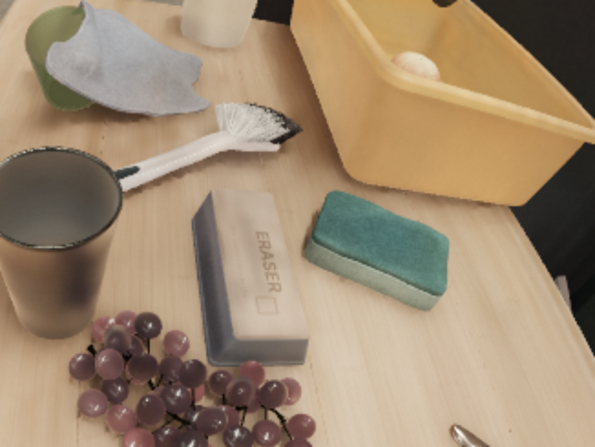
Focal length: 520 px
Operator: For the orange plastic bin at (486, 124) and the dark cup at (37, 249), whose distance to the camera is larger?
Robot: the orange plastic bin
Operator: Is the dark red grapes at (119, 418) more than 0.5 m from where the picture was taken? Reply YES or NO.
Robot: NO
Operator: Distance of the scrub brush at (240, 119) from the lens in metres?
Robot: 0.434 m
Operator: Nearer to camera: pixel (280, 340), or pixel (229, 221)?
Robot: pixel (280, 340)
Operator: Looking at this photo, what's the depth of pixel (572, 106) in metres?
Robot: 0.520 m
